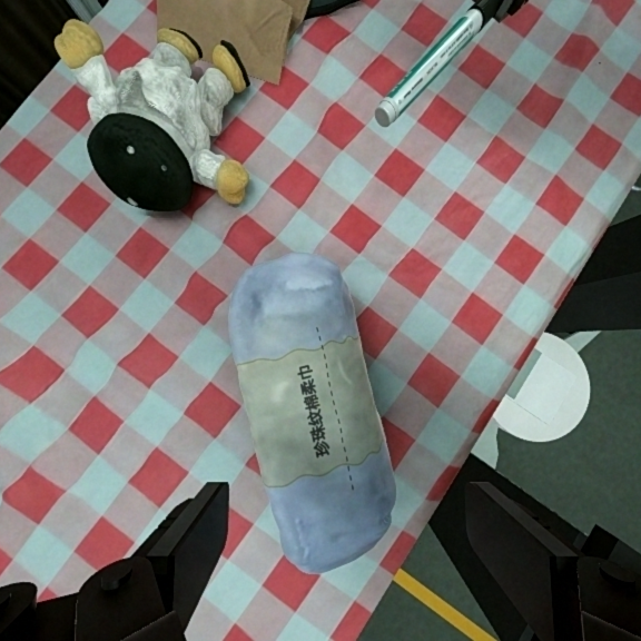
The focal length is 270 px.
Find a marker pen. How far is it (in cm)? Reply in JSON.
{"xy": [405, 87], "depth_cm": 18.7}
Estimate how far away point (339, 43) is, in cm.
31.5
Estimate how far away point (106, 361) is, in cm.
28.2
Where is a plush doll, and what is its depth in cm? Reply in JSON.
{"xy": [168, 148], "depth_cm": 24.1}
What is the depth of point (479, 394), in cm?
28.6
